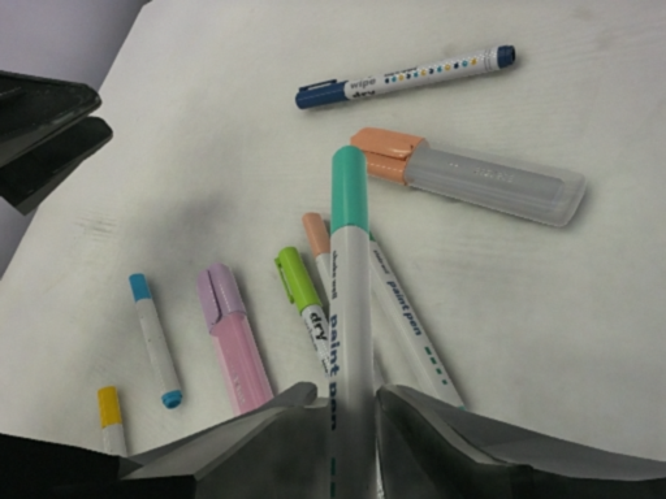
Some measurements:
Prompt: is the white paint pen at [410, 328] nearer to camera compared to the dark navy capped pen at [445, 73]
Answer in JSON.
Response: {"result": true}

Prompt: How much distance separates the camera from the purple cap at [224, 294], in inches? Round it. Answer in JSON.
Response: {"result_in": 10}

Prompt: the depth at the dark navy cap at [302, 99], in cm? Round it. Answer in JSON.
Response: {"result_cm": 28}

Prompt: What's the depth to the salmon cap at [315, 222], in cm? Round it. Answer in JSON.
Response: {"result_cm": 23}

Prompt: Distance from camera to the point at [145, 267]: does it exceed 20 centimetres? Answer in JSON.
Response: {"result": true}

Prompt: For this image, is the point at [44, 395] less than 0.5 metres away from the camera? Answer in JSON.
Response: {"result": true}

